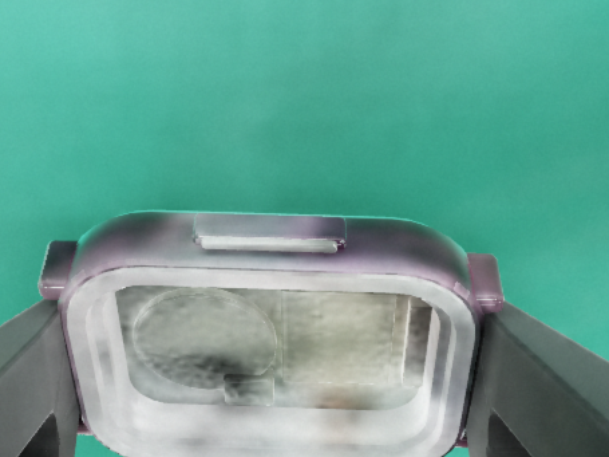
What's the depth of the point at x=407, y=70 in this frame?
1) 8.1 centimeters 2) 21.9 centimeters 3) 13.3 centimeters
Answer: 3)
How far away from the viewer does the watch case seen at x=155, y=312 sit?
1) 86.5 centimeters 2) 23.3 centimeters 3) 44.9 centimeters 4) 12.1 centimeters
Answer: 4)
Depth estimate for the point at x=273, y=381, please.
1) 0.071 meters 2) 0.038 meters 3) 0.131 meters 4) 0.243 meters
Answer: 3)
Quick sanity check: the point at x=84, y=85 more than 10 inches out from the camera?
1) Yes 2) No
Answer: 2)
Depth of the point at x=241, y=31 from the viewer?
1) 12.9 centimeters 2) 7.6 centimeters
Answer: 1)
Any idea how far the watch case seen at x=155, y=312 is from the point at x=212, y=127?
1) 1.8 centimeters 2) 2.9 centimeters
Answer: 2)
